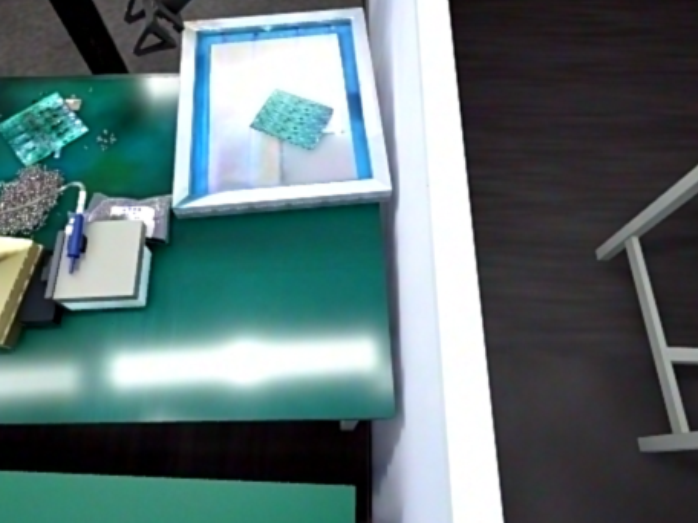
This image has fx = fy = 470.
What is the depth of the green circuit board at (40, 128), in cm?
98.7
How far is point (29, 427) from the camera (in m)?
1.50
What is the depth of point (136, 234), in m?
0.85
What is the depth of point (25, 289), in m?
0.84
